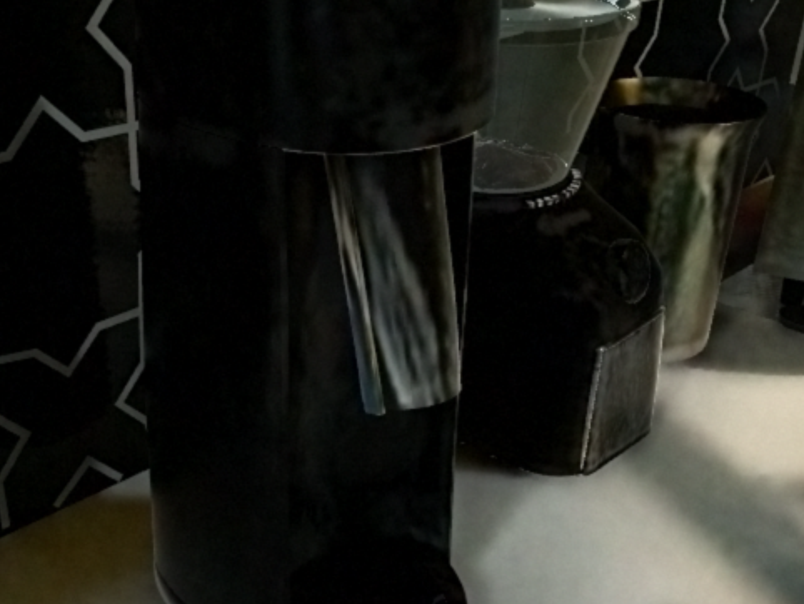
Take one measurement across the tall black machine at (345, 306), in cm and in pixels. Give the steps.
True span ≈ 14.4 cm
Edge pixels: (141, 306), (464, 306)
Span in pixels = 464 − 141 = 323 px
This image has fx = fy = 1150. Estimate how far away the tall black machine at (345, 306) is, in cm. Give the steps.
Depth = focal length × true span / span in pixels = 1150 × 14.4 / 323 = 51.3 cm
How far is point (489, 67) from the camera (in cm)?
43.3
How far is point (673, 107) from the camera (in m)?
0.844
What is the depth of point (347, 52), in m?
0.398
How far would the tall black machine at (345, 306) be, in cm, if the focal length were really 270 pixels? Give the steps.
Depth = focal length × true span / span in pixels = 270 × 14.4 / 323 = 12.0 cm
